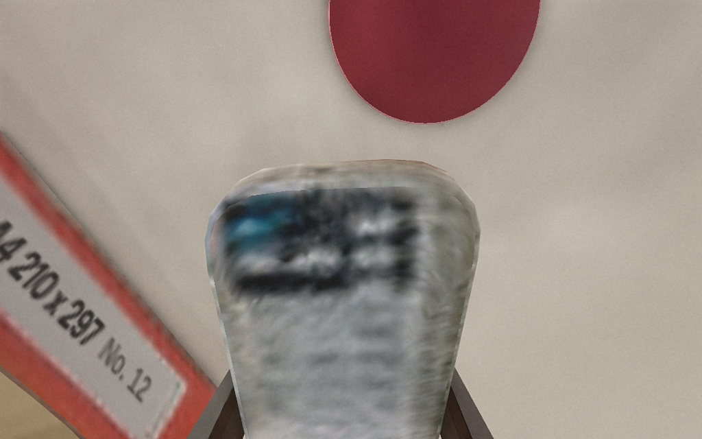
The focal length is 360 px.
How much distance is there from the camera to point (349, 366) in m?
0.095

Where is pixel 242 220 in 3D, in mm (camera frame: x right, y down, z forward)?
(-23, 0, 78)

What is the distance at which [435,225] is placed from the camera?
7.7 cm

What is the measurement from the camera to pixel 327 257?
3.20 inches

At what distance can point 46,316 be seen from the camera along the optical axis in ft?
0.549

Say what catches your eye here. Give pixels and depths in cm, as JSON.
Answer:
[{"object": "white tapered block", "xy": [330, 296], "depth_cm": 8.6}]

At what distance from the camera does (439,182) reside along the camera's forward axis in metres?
0.075

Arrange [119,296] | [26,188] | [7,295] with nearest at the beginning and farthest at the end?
[7,295] → [26,188] → [119,296]

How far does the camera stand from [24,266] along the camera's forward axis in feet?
0.546

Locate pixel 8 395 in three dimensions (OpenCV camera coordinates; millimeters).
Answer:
(-232, 119, 246)

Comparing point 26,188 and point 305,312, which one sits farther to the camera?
point 26,188

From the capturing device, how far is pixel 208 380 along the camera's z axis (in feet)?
0.794

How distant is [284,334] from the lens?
0.299 ft

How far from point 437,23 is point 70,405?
9.27 inches

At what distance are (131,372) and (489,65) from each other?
0.238 m

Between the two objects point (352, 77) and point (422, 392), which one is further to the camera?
point (352, 77)
